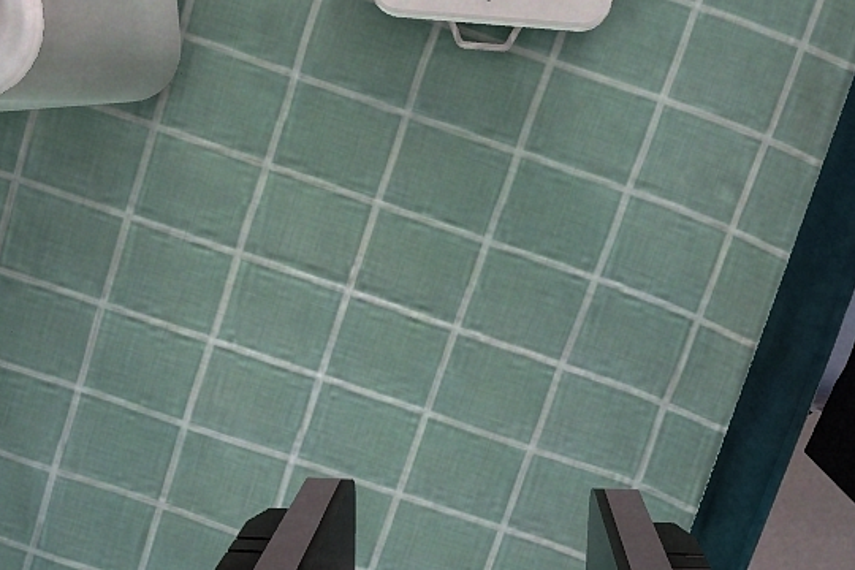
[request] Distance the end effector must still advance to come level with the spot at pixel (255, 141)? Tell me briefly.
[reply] 28.2 centimeters from the fingertips.
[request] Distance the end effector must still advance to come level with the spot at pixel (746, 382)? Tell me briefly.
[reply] 28.3 centimeters from the fingertips.
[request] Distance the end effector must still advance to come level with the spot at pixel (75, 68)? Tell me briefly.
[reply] 17.9 centimeters from the fingertips.
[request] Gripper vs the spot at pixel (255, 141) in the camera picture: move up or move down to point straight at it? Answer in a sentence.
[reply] Go up.
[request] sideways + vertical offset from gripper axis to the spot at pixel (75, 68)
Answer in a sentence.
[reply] Correction is 12.6 centimeters left and 7.7 centimeters up.
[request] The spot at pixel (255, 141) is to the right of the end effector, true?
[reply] No
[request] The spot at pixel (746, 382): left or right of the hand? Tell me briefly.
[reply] My answer: right.
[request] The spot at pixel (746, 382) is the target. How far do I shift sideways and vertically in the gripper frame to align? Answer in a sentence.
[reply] It's 10.9 centimeters right and 4.9 centimeters down.
